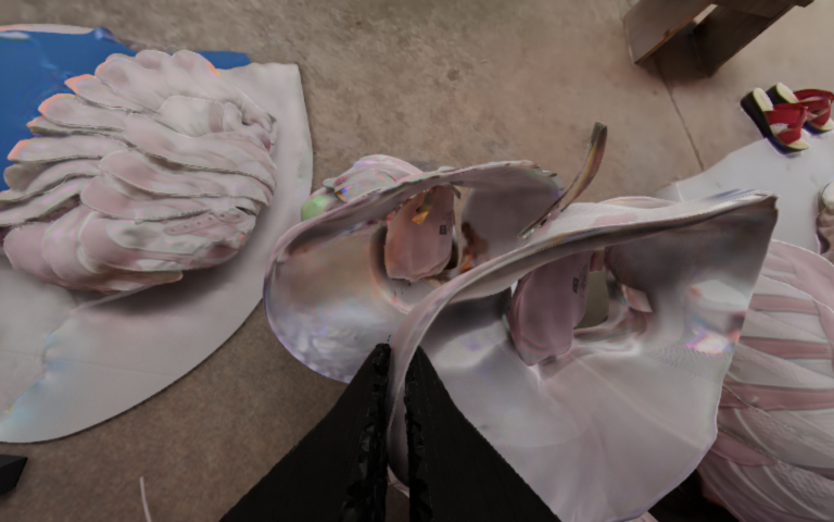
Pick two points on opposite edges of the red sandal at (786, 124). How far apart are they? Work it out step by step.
Physical size: about 21.9 cm
Edge pixels: (761, 89), (804, 149)
Size in the image = sqrt((804 - 761)^2 + (149 - 89)^2) = 74 px
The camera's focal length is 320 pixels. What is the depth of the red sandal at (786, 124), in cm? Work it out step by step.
Distance = focal length * physical size / size in the image = 320 * 21.9 / 74 = 94.7 cm
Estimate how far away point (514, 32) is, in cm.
86.6
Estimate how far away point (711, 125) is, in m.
0.943
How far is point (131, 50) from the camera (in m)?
0.621
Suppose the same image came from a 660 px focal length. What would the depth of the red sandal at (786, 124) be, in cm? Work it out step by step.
Distance = focal length * physical size / size in the image = 660 * 21.9 / 74 = 195.3 cm
